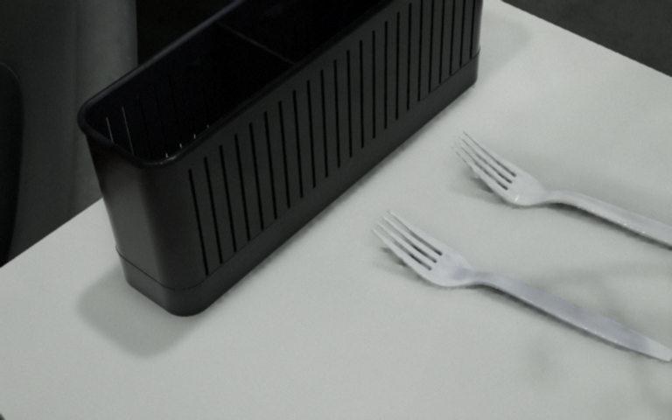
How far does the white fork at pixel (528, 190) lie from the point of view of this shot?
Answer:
Approx. 637 mm
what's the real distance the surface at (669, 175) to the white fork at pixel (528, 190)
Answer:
Approx. 80 mm
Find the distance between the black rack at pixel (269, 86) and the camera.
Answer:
Approx. 542 mm
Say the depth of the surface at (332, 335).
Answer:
Approx. 577 mm
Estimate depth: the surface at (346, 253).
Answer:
Approx. 616 mm
